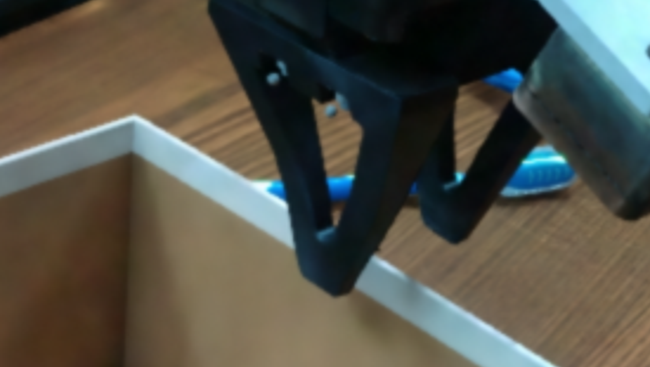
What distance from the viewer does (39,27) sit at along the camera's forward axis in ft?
2.719

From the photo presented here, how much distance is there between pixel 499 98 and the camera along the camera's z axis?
0.801m

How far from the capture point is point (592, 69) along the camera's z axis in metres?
0.344

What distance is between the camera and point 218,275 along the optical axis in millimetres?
520

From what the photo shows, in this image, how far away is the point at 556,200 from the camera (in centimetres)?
71.6

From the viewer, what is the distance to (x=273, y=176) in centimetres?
71.4

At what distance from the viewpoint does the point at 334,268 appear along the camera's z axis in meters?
0.429

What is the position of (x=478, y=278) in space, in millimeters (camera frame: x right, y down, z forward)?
(62, 38, 654)

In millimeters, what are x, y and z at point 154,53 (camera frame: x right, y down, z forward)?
(-84, -64, 813)

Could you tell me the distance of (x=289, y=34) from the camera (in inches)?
15.52

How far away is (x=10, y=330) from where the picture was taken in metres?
0.530
